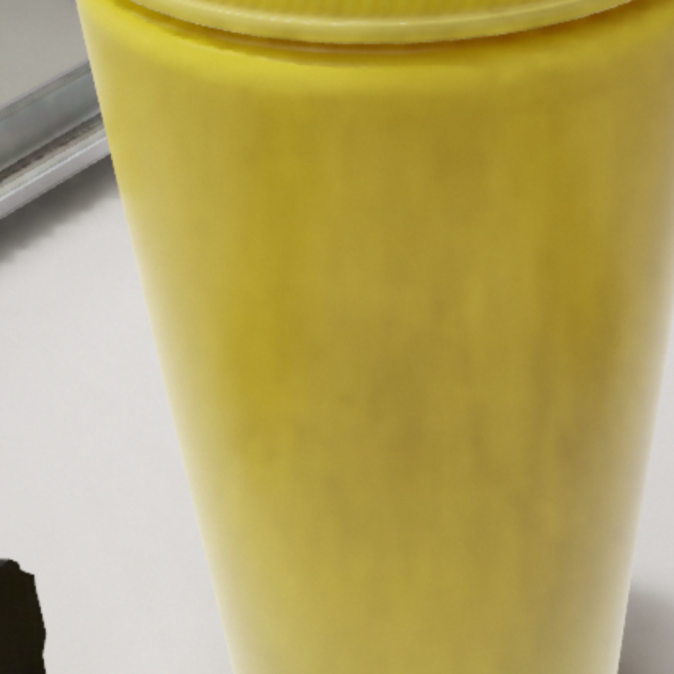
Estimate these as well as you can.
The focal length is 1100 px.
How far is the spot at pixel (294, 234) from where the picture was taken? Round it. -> 4 inches
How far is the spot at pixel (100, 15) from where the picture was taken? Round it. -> 4 inches
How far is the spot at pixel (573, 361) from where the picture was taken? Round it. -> 4 inches
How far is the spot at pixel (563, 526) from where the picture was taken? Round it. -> 5 inches
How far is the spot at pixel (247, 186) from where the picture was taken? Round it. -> 4 inches
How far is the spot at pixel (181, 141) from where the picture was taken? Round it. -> 4 inches
